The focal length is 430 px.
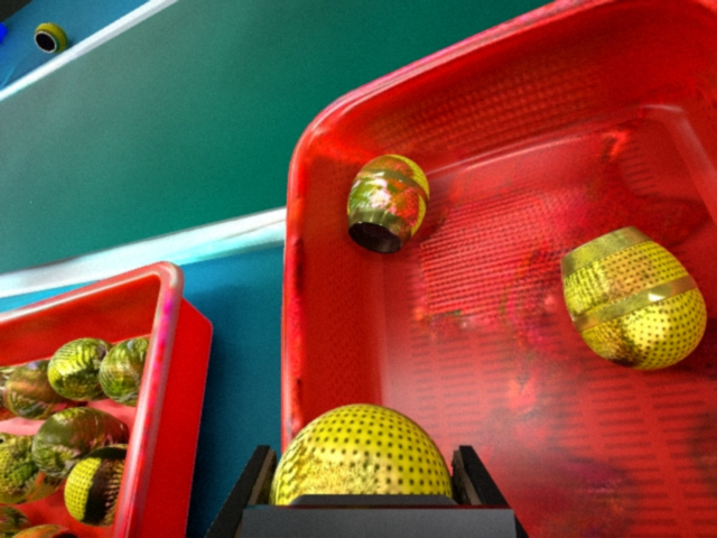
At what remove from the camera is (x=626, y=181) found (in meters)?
0.257

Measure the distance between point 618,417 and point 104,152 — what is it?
694 millimetres

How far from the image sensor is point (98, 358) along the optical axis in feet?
1.205

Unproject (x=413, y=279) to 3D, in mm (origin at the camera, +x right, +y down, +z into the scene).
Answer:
(39, 7, 299)

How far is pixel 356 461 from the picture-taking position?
0.359 ft

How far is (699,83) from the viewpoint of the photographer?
23.4 cm

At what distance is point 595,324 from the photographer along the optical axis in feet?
0.649

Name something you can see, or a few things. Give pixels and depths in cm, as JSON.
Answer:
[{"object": "yellow dotted container", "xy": [653, 308], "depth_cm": 18.3}]

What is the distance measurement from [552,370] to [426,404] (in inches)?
3.00

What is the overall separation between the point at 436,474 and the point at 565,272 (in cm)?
14.0

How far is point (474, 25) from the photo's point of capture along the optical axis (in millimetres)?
385

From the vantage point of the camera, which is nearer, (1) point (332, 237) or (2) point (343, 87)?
(1) point (332, 237)

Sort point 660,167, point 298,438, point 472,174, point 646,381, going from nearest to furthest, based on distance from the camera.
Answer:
point 298,438, point 646,381, point 660,167, point 472,174

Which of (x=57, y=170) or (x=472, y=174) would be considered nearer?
(x=472, y=174)

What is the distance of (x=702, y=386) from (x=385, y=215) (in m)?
0.185

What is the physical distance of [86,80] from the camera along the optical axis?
0.780m

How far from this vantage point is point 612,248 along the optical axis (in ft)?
0.648

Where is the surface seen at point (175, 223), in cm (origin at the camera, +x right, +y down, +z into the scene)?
(-20.3, -5.0, 47.6)
